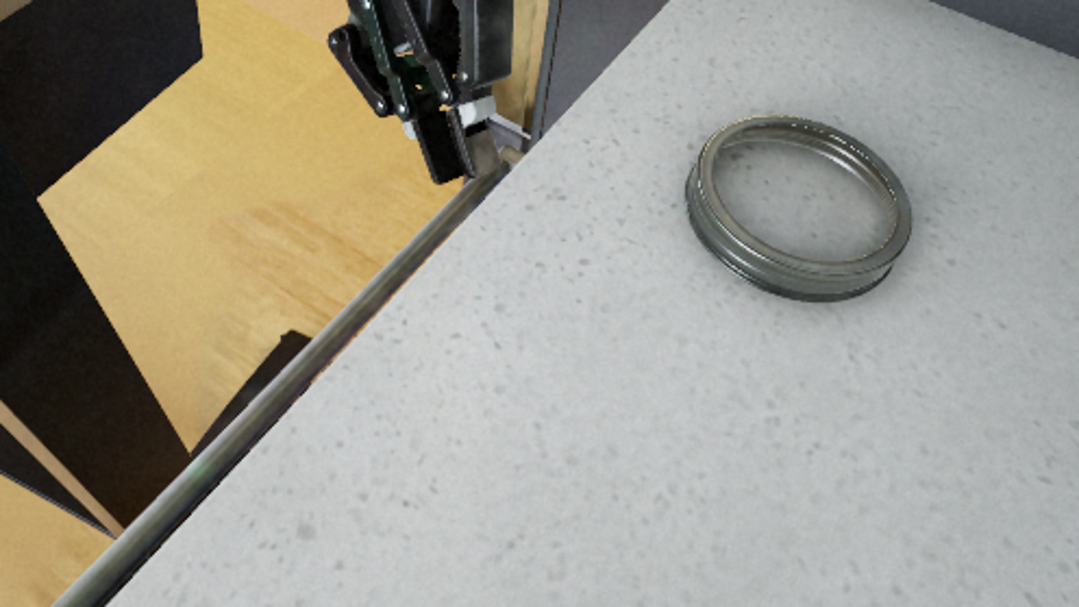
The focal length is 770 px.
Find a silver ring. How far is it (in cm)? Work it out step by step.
Location: (745, 253)
Endpoints: (698, 159), (896, 258)
Size in pixels = √((896 − 698)² + (258 − 159)²) = 221 px
Physical size ≈ 8.2 cm
Distance = focal length × physical size ÷ size in pixels = 770 × 8.2 ÷ 221 = 28.6 cm
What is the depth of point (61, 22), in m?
0.512
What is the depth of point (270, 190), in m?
1.467
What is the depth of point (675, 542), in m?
0.234
